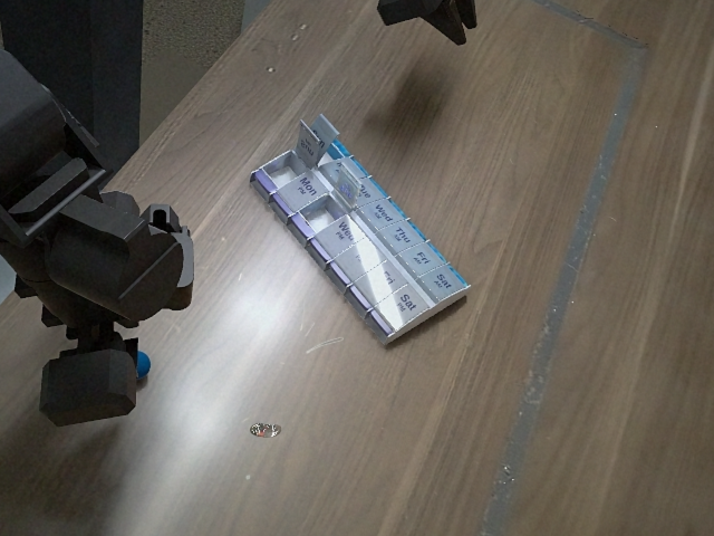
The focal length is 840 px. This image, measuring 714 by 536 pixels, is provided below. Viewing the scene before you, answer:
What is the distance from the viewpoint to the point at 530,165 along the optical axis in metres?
0.985

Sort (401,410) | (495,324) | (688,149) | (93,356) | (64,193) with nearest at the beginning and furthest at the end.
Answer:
(64,193) → (93,356) → (401,410) → (495,324) → (688,149)

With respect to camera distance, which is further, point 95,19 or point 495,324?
point 95,19

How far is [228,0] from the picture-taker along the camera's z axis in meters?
2.328

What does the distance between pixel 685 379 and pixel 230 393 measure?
0.464 m

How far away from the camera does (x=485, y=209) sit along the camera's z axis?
0.930 meters

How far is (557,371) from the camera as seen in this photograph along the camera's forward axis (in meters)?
0.830

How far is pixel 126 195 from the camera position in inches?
26.30

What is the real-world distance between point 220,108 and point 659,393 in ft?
1.804

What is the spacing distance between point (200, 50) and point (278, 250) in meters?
1.501

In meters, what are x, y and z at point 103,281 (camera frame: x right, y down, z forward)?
(-0.148, 0.008, 0.490)

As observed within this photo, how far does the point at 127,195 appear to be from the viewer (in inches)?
26.33

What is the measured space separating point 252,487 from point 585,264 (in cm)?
44.3

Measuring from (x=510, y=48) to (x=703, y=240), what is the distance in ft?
1.141

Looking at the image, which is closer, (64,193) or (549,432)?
(64,193)

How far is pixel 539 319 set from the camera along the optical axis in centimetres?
86.0

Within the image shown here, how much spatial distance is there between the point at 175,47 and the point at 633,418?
1.705 m

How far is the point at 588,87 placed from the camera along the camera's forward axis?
1.093 meters

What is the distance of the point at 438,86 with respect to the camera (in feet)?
3.369

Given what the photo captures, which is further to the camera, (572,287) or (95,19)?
(95,19)

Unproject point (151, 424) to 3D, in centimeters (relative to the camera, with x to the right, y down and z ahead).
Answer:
(-17.2, 13.1, 70.4)

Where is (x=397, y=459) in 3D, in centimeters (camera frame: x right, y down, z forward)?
(3.6, 16.8, 73.8)

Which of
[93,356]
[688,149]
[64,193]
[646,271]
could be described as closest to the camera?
[64,193]
